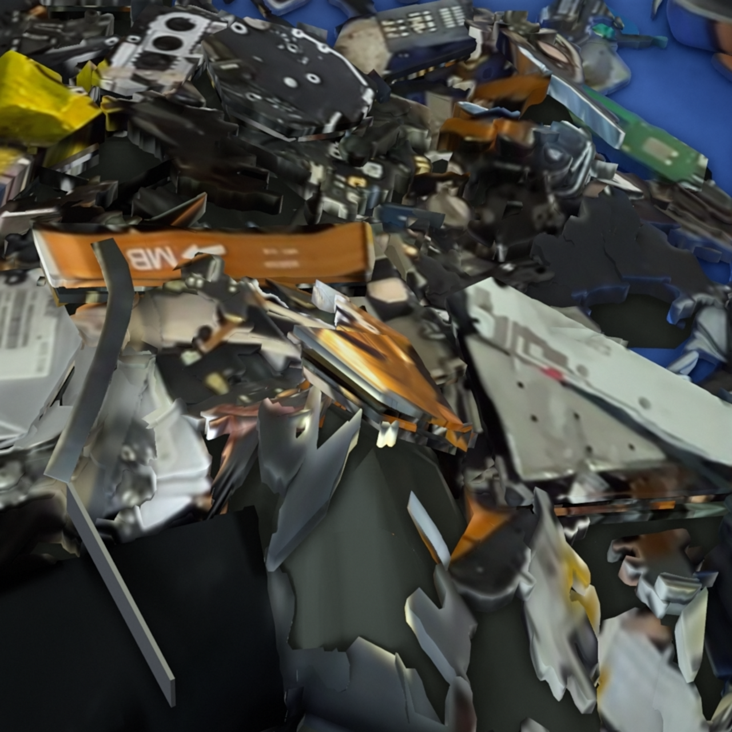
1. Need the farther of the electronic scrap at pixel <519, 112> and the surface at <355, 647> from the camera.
the electronic scrap at pixel <519, 112>
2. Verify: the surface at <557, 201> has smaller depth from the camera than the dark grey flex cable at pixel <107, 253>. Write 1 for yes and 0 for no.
0
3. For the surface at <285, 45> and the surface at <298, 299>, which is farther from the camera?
the surface at <285, 45>
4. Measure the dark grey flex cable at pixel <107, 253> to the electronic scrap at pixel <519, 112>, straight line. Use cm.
13.3 cm
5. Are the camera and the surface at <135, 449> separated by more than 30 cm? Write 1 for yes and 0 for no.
1
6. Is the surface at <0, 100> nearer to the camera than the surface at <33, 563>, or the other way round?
the surface at <33, 563>
